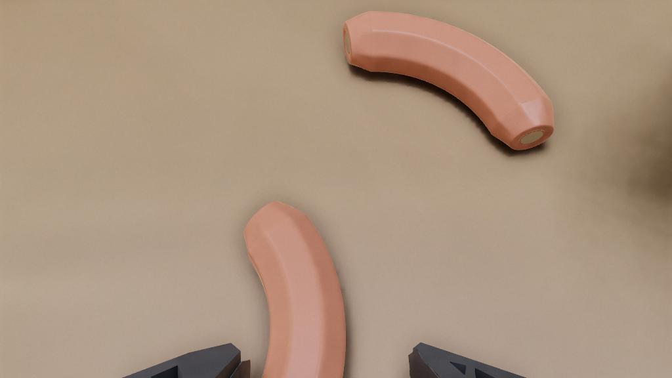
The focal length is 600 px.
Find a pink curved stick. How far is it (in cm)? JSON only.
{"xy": [305, 351], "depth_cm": 12.9}
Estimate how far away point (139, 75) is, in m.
0.183
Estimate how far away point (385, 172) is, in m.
0.170
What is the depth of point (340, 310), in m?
0.138
